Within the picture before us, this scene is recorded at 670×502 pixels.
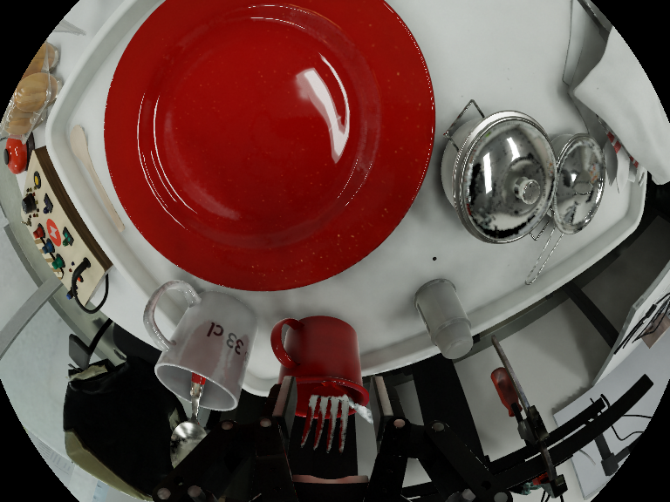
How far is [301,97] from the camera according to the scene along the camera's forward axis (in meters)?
0.143

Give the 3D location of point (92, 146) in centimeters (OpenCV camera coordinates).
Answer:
(-24.4, -10.5, 14.5)

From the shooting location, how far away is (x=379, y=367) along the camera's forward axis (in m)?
0.255

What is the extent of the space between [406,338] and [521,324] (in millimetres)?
1600

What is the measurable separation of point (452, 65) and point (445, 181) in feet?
0.298

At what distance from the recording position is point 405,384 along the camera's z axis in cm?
145.6

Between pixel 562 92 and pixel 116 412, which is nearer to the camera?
pixel 562 92

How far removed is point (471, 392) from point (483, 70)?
62.74 inches

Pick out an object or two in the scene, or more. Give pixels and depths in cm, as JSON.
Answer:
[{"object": "red plate", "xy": [346, 96], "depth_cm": 14.4}, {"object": "fork", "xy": [332, 390], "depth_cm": 14.8}, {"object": "grey shaker", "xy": [431, 304], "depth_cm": 20.6}, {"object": "steel pot", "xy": [453, 159], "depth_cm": 14.6}, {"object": "white mug", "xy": [216, 339], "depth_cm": 18.4}]

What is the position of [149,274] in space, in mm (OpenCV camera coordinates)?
(-203, 26, 217)

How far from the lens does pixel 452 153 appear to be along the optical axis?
0.485 feet

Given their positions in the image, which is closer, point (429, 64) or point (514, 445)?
point (429, 64)

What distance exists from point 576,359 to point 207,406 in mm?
1749

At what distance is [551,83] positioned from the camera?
0.398 ft

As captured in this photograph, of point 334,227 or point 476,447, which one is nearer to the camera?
point 334,227

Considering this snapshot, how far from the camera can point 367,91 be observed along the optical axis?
137mm

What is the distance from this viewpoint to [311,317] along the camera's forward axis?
0.242m

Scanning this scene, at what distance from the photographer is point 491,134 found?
11.7 cm
